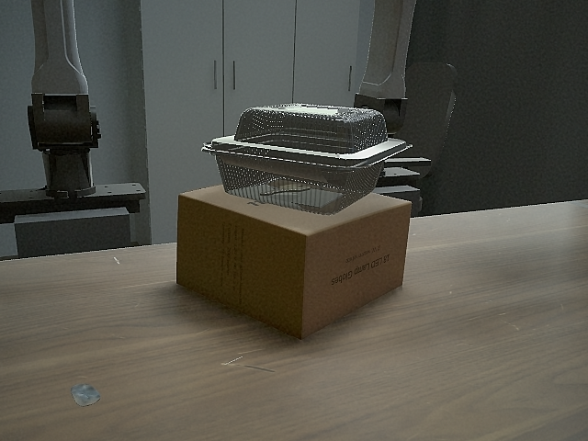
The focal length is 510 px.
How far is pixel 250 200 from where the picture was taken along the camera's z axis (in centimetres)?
44.2

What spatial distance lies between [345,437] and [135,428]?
0.390 ft

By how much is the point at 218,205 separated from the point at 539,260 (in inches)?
14.87

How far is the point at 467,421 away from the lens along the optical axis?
0.306 metres

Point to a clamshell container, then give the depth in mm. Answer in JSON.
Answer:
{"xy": [328, 166], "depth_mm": 374}

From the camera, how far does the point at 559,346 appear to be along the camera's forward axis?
395 millimetres

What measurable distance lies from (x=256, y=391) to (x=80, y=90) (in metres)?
0.495

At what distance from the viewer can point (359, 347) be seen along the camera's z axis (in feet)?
1.257

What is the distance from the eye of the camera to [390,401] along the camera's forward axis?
32.2cm

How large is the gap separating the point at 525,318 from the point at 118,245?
1.707ft

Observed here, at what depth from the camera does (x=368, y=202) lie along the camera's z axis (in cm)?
45.6

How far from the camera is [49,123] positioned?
0.650 meters

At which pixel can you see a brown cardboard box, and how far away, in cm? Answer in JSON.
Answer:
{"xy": [295, 292], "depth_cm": 38.2}

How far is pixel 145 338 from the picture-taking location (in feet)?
1.263

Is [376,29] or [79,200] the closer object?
[79,200]

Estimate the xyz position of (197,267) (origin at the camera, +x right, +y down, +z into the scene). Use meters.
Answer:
(-0.086, 0.042, 0.455)

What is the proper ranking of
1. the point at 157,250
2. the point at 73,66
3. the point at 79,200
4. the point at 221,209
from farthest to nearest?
the point at 79,200 → the point at 73,66 → the point at 157,250 → the point at 221,209

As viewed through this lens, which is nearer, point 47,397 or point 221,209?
point 47,397

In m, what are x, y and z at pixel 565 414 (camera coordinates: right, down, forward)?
(0.167, 0.120, 0.315)
